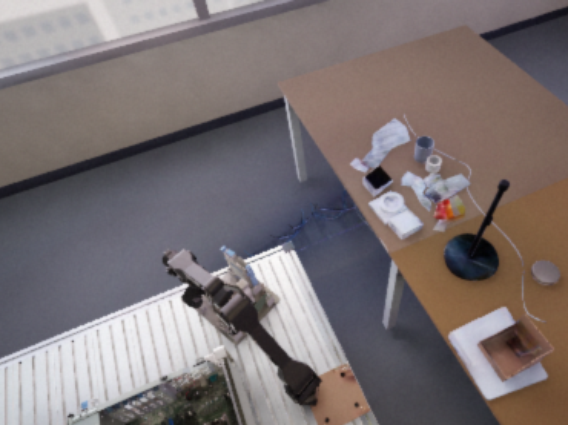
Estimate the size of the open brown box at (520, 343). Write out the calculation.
Real size ≈ 18.2 cm
Edges: (489, 363), (540, 332)
Apparent size = √((540 − 489)² + (363 − 332)²) = 60 px
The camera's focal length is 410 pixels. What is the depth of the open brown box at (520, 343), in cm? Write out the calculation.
Depth = focal length × real size / apparent size = 410 × 18.2 / 60 = 124.4 cm
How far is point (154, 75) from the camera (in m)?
2.658
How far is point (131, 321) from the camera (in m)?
1.384
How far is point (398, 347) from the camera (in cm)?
213.9
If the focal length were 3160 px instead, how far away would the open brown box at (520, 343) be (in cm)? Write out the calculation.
Depth = focal length × real size / apparent size = 3160 × 18.2 / 60 = 958.5 cm
